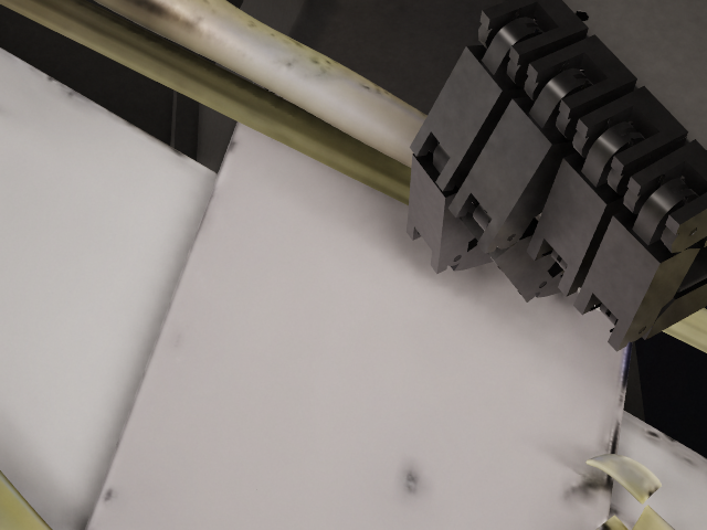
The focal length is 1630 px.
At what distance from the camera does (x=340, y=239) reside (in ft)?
2.329

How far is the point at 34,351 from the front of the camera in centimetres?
64.5

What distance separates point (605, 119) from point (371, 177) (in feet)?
0.594

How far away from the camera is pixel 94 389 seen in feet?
2.118

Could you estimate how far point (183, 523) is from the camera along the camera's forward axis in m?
0.612

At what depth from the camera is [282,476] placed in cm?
63.8

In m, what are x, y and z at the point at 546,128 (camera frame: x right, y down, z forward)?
(0.069, -0.049, 0.587)

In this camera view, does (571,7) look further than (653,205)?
Yes

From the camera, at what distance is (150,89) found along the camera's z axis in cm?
121.1

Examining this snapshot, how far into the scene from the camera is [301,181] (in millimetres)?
719

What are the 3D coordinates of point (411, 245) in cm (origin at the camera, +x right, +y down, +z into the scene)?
(2.6, -0.9, 72.2)

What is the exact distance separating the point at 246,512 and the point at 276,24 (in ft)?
1.498

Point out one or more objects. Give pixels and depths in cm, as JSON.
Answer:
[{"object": "hammer", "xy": [377, 126], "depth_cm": 70.3}]

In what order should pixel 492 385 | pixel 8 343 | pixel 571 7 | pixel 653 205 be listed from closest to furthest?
pixel 653 205
pixel 571 7
pixel 8 343
pixel 492 385

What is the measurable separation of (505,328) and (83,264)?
0.185 metres

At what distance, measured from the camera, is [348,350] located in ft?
2.231

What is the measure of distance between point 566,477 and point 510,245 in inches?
4.61
